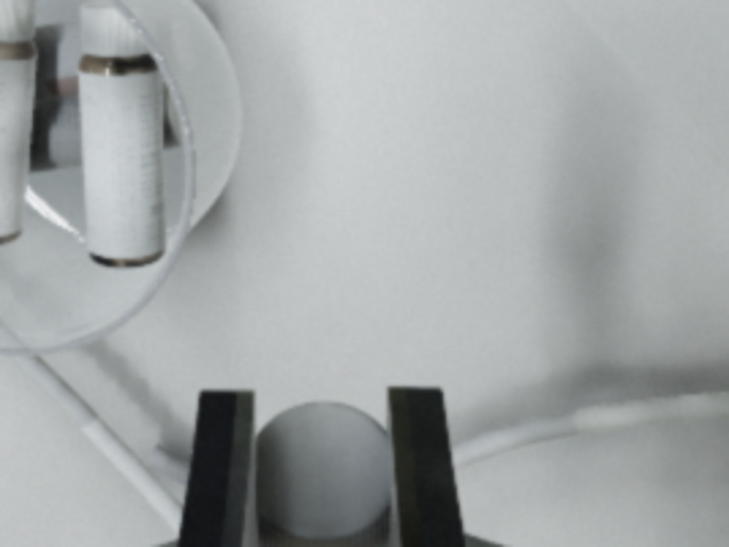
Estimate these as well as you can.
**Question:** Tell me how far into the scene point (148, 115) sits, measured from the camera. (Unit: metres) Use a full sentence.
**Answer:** The range from the camera to point (148, 115) is 0.308 m.

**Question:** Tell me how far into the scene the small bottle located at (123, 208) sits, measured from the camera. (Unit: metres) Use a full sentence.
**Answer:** The range from the camera to the small bottle located at (123, 208) is 0.314 m.

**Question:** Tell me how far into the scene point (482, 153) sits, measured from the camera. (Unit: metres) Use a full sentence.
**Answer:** The range from the camera to point (482, 153) is 0.339 m.

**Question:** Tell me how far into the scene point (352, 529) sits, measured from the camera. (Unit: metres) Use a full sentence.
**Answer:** The range from the camera to point (352, 529) is 0.141 m.

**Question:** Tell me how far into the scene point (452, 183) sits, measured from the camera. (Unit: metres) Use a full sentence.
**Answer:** The range from the camera to point (452, 183) is 0.344 m.

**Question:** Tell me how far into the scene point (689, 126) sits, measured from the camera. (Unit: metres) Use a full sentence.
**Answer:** The range from the camera to point (689, 126) is 0.326 m.

